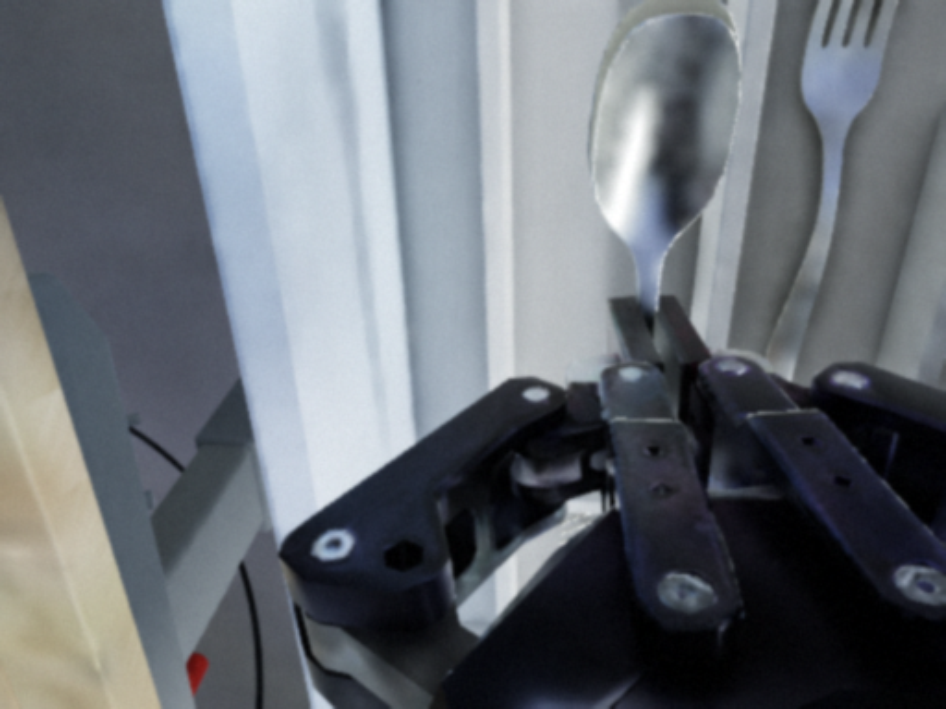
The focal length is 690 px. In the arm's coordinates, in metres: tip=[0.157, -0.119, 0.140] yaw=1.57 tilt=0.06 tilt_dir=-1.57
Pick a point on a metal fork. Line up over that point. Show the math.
Metal fork: at (837, 71)
Going straight down, the gripper lands at: (608, 218)
Gap right in the picture ≈ 0.074 m
Gap up in the picture ≈ 0.047 m
Picture right, in the arm's axes = (cos(yaw), sin(yaw)) = (cos(1.57), sin(1.57)) = (0.001, 1.000)
Picture up, in the arm's axes = (-sin(yaw), cos(yaw)) = (-1.000, 0.001)
Move = gap right * picture right + gap up * picture up = 0.074 * (0.001, 1.000) + 0.047 * (-1.000, 0.001) = (-0.047, 0.074) m
Target = tip + move = (0.157, -0.119) + (-0.047, 0.074) = (0.110, -0.045) m
Distance to move = sqrt((-0.047)^2 + 0.074^2) = 0.088 m
Lined up before the move (within 0.02 m)? 0.088 >= 0.02, so no
